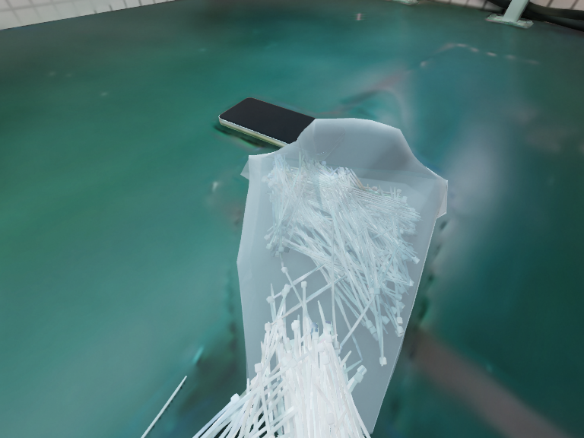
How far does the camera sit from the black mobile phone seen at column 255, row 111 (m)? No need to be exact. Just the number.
0.35
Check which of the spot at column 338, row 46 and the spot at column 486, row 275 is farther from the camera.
spot at column 338, row 46
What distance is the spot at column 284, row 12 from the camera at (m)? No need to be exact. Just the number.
0.73
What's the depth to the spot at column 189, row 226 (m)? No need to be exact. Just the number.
0.24
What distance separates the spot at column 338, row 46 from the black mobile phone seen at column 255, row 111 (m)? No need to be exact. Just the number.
0.33
